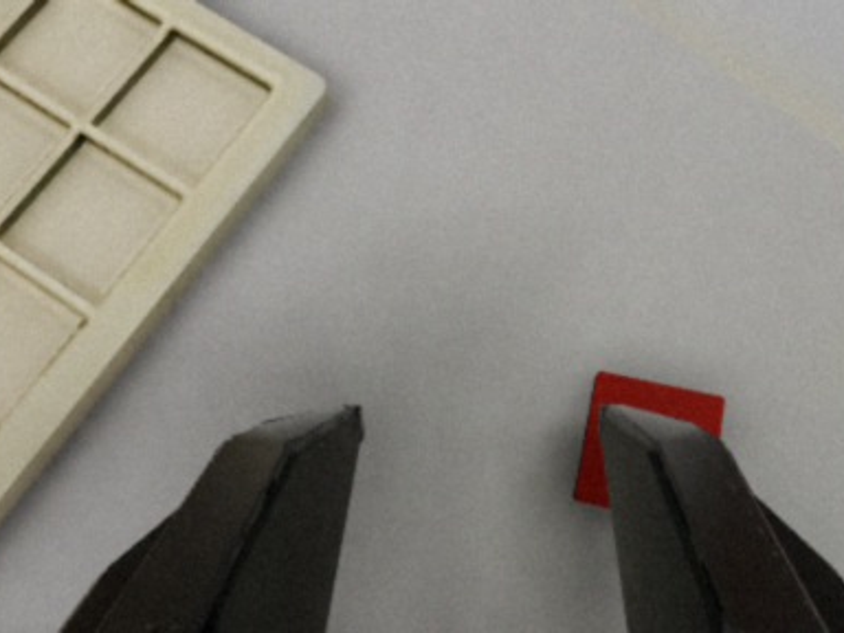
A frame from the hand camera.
### How do I get my jaws over to the spot at pixel (715, 146)? Need all three directions. I need it in m.
right: 0.049 m, then up: 0.031 m, then forward: 0.058 m

### Along the line the hand is pointing, how far ahead of the fingertips does the spot at pixel (737, 418) lie (m)?
roughly 0.024 m

### If I want the jaws centered on the spot at pixel (737, 418) vertically in the wrist view, how far up or down do I go (m)?
down: 0.015 m

### Gripper needs to go left or right to reach the spot at pixel (737, 418)?
right

